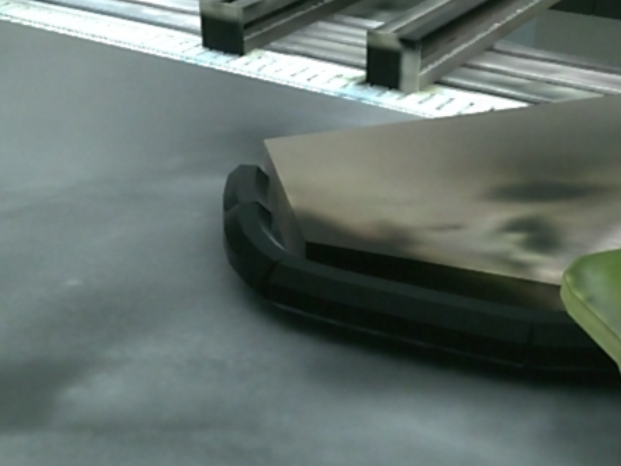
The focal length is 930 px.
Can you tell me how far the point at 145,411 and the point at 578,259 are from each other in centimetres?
12.8

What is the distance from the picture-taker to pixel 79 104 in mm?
477

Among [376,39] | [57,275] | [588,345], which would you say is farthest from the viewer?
[376,39]

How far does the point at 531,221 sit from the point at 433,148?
2.54 inches

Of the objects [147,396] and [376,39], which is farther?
[376,39]

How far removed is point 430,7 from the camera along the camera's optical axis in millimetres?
516

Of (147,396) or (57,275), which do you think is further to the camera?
(57,275)

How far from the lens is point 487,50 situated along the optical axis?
0.557 m

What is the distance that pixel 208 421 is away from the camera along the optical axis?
26.5 cm

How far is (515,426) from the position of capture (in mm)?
262

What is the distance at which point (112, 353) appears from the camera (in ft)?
0.961

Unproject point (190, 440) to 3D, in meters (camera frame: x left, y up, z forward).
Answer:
(0.034, -0.058, 0.258)

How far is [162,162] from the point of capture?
41.5 cm

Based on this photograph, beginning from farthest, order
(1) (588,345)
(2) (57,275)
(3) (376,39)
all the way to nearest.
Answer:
(3) (376,39), (2) (57,275), (1) (588,345)

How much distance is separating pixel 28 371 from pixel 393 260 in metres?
0.121

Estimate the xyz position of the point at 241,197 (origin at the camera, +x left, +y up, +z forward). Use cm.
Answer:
(2.5, 1.3, 33.8)

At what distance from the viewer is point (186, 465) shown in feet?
0.818

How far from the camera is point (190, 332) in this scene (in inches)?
11.90

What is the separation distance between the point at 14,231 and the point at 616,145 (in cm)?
23.8

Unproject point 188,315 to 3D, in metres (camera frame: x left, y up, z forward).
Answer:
(0.041, -0.028, 0.311)

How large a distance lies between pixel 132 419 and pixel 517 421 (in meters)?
0.110

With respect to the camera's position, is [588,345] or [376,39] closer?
[588,345]

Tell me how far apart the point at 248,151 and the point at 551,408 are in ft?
0.665
